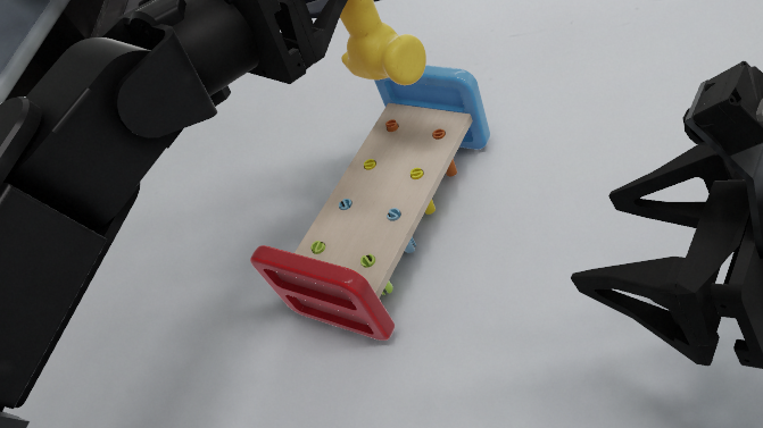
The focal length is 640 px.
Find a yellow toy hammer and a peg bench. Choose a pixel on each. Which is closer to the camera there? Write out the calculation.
Yellow toy hammer: at (384, 45), depth ≈ 49.1 cm
Peg bench: at (382, 190), depth ≈ 56.3 cm
Comparison: 49.1 < 56.3
Closer to the camera: yellow toy hammer
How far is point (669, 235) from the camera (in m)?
0.529
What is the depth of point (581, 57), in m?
0.683
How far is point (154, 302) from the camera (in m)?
0.619
